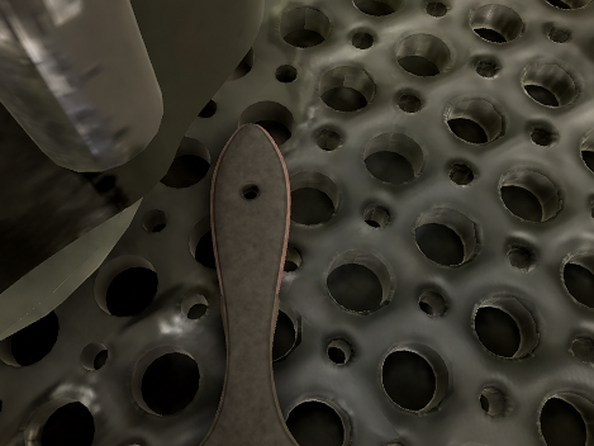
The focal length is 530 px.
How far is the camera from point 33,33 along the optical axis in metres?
0.05

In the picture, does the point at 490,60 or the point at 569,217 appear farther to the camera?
the point at 490,60

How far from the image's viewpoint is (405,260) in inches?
7.76

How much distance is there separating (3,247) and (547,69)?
0.742 ft

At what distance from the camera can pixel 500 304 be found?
0.20 meters

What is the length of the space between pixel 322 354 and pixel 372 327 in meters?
0.02

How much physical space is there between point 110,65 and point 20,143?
2.9 centimetres

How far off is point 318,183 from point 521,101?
90mm

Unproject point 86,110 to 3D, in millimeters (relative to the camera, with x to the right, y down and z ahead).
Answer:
(-26, -14, 66)

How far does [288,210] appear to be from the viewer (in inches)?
7.77

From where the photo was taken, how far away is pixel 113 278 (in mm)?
207

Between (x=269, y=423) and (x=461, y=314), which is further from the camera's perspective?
(x=461, y=314)

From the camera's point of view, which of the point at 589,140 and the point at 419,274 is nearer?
the point at 419,274

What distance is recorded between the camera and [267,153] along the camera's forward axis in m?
0.20

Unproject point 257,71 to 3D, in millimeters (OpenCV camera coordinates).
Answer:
(-17, -65, 228)

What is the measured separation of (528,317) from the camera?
0.20 meters

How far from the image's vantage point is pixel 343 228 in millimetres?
201

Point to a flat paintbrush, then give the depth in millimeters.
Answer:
(251, 393), 170 millimeters
